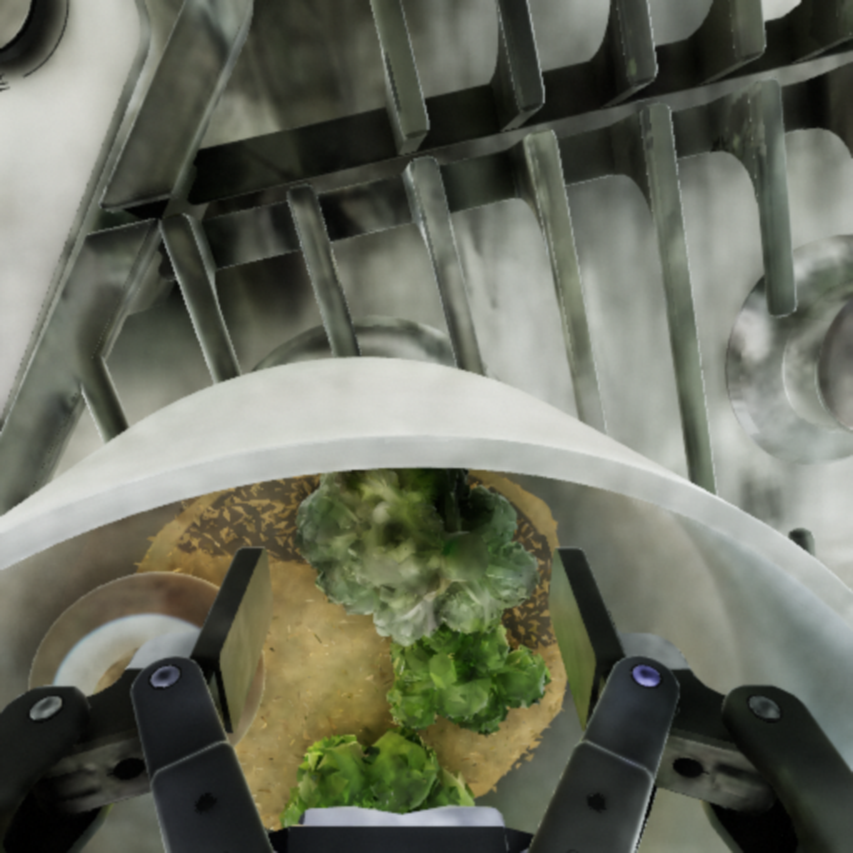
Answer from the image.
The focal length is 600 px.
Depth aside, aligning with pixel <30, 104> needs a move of 11.4 cm to the left and 11.3 cm up.
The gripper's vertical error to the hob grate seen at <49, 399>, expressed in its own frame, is 3.8 cm up.
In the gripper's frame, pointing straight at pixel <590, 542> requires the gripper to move down.
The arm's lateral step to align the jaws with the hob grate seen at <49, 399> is 10.1 cm to the left.
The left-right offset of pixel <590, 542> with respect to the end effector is 5.7 cm to the right.
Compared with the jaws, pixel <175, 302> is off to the left.
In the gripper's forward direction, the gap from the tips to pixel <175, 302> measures 9.5 cm.
